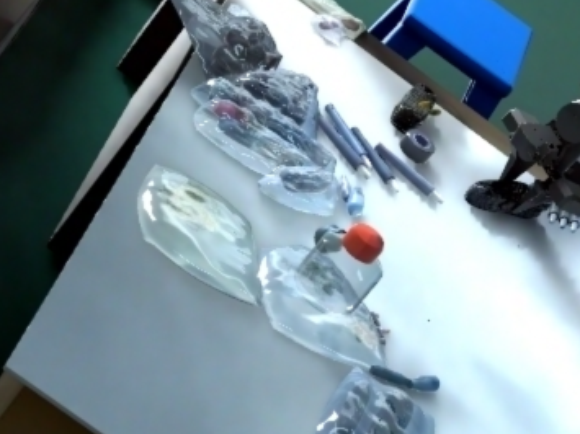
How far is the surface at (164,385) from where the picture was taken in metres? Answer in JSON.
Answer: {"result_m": 3.66}
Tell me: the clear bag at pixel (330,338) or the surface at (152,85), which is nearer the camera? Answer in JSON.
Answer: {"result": "clear bag at pixel (330,338)"}
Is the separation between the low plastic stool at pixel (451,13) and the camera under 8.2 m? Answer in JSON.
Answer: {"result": true}
